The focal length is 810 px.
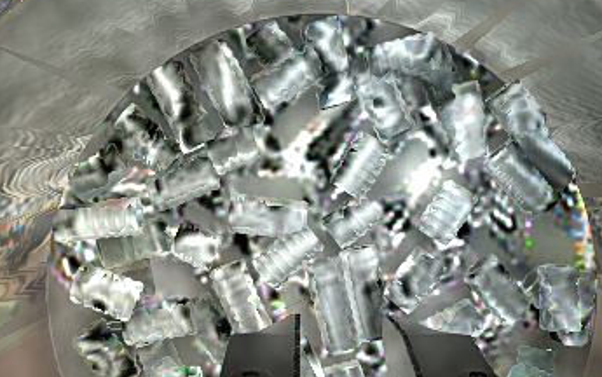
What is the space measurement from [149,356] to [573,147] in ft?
0.38

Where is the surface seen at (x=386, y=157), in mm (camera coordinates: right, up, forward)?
(21, 7, 199)

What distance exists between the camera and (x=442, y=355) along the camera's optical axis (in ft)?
0.46

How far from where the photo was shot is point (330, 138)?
0.678 ft

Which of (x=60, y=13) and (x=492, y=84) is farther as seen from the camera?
(x=492, y=84)

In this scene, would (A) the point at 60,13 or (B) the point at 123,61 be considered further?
(B) the point at 123,61

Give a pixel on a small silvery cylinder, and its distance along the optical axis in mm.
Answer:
(334, 288), 197 mm

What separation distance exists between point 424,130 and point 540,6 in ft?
0.20

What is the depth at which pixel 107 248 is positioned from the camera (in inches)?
7.67

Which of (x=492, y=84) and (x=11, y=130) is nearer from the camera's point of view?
(x=11, y=130)

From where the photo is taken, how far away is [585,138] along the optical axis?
190 mm

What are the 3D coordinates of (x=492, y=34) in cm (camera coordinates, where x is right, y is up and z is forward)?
(4.3, 3.5, 18.3)

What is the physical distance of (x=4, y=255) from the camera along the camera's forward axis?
0.592 ft

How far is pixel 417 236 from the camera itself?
20.7cm

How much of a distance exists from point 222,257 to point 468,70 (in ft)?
0.26

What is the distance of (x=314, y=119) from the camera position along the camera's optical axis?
8.13 inches

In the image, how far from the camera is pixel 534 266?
0.680 ft

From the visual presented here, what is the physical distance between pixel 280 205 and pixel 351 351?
0.04 meters
